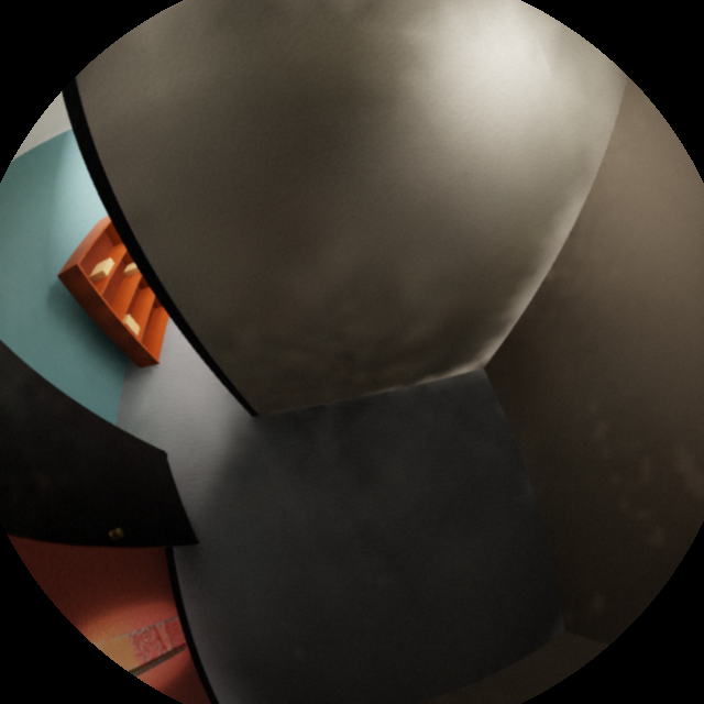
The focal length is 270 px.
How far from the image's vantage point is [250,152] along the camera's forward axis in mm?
628

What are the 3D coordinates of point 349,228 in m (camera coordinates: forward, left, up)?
(0.961, 0.011, 0.476)

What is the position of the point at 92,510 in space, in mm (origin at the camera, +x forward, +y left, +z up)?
(747, 1346, -826)

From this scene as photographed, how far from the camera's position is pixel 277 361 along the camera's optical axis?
5.220ft

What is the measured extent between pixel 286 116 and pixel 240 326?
3.198 feet

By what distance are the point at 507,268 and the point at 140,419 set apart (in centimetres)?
339.3

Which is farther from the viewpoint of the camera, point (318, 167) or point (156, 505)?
point (156, 505)

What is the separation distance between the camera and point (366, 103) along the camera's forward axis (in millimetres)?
568

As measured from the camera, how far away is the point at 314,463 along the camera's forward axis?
1.990m

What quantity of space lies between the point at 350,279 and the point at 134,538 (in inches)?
75.29

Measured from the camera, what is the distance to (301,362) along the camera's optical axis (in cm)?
166.0

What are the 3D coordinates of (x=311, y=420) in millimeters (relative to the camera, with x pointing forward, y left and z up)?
(2191, 337, -577)

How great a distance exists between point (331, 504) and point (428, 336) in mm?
1423

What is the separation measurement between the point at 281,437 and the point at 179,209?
6.051 ft

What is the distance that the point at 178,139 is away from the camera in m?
0.507

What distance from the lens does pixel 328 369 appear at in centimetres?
179.6

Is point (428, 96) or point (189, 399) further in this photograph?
point (189, 399)

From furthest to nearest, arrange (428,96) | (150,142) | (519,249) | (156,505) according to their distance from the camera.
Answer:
(156,505) > (519,249) > (428,96) > (150,142)

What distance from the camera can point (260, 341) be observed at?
1400mm

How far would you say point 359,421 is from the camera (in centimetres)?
218.8

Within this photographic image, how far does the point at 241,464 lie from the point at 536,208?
2641 mm

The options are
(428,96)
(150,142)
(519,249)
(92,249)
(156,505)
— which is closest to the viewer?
(150,142)

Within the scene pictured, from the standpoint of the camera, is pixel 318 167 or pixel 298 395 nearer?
pixel 318 167
